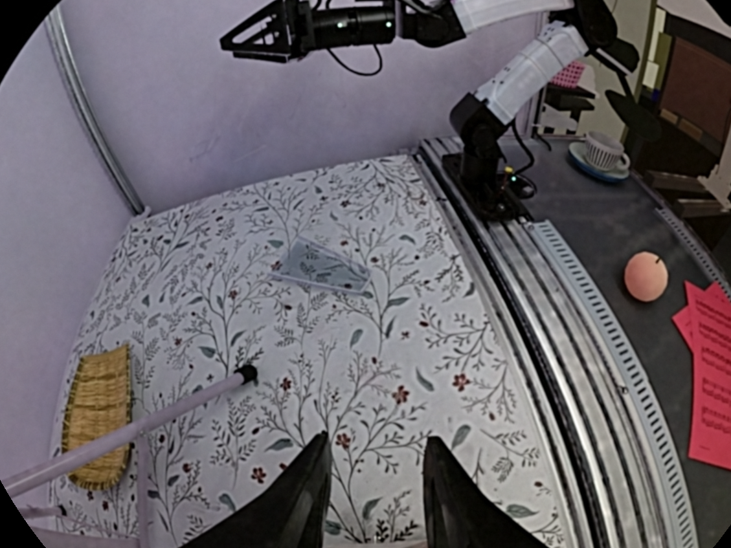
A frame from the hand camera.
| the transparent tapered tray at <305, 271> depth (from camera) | 39.6 centimetres |
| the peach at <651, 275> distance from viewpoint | 25.7 centimetres |
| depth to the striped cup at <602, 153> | 44.2 centimetres |
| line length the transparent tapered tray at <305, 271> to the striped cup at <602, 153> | 62.3 centimetres |
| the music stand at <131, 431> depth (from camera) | 15.3 centimetres |
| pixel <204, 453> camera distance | 24.9 centimetres |
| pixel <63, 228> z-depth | 37.8 centimetres |
